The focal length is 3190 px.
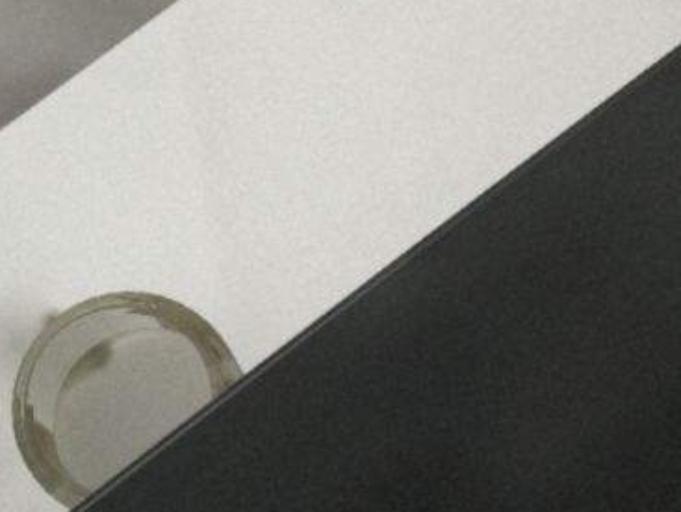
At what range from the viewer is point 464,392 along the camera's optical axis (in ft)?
2.100

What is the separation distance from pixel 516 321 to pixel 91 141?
0.978 feet

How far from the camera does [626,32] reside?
912 mm

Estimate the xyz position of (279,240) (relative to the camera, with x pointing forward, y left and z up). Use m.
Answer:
(0.909, 0.017, 0.004)

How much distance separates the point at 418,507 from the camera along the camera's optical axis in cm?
63.7

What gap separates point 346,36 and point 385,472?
0.298 m

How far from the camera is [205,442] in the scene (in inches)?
25.25

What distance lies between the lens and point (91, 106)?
3.010 feet

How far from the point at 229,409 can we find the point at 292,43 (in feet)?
0.951

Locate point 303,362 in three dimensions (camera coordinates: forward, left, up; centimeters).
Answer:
(64.3, 0.7, -2.2)

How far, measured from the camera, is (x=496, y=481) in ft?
2.090

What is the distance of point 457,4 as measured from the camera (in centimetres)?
91.6

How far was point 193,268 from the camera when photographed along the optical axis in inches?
35.79

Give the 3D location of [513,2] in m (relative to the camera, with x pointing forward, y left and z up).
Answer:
(0.915, -0.050, 0.073)

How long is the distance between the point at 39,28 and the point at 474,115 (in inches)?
39.26

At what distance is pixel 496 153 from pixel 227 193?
0.255 feet

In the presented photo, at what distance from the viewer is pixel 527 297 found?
642mm
